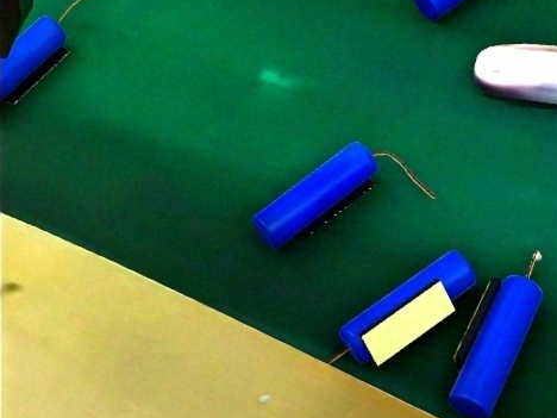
| the pale yellow rectangle near (404, 319) span (cm) | 4.4 |
| the pale yellow rectangle near (404, 319) vs the rounded capsule farther | rounded capsule |
